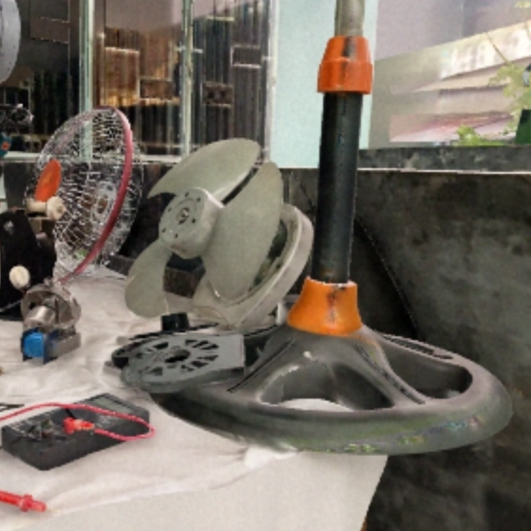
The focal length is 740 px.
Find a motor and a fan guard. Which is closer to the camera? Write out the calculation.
Motor: at (63, 337), depth ≈ 99.5 cm
Fan guard: at (50, 172), depth ≈ 151.8 cm
Depths: 99.5 < 151.8
Closer: motor
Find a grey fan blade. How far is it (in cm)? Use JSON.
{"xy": [257, 206], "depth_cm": 116.3}
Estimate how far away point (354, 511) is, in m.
0.805
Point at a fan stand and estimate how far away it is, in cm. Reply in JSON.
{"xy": [356, 375], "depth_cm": 81.3}
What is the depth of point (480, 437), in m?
0.748
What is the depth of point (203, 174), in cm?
131.0
